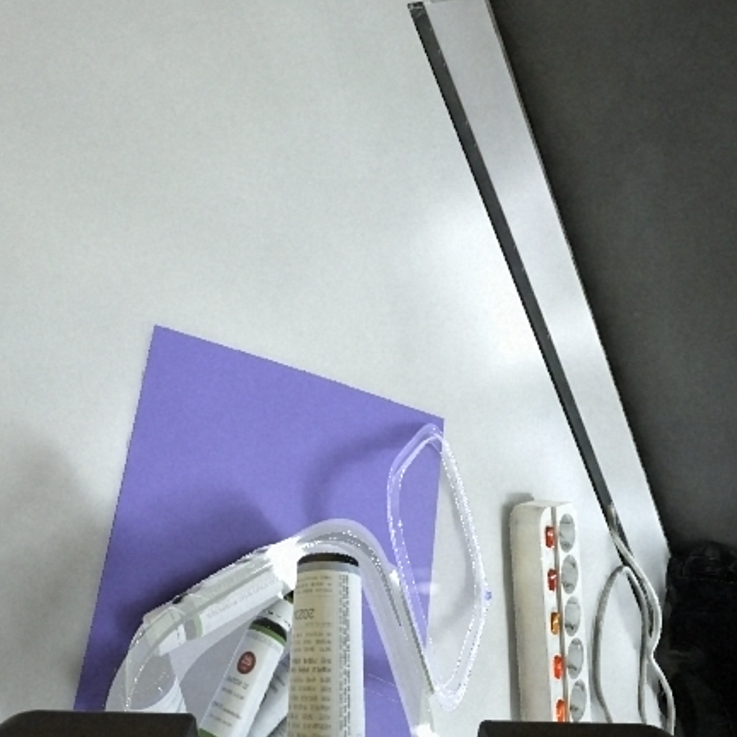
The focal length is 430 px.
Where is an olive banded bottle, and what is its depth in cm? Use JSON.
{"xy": [246, 678], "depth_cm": 22.6}
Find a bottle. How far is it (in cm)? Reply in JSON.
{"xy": [331, 589], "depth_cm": 14.5}
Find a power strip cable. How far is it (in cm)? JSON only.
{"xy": [601, 609], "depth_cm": 56.3}
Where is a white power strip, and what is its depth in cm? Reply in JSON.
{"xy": [545, 522], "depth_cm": 42.9}
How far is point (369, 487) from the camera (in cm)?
33.1
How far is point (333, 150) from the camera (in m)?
0.33
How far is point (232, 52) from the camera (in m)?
0.28
